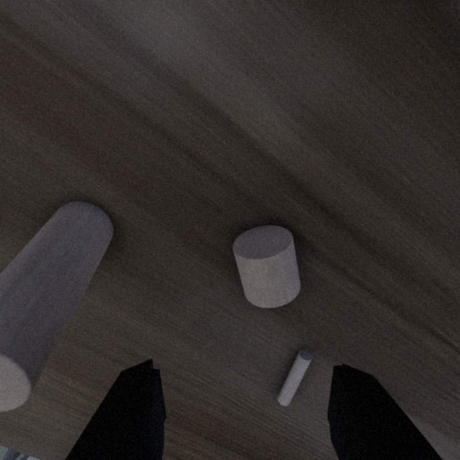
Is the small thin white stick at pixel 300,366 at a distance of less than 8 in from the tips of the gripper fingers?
Yep
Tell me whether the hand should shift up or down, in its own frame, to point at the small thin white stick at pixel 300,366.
Down
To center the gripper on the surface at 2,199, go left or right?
Left
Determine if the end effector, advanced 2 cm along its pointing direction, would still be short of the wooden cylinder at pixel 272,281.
Yep
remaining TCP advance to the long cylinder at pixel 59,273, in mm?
32 mm
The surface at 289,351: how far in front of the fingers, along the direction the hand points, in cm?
9.8 cm
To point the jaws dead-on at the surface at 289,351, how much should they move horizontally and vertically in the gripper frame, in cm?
3.3 cm right, 7.4 cm down
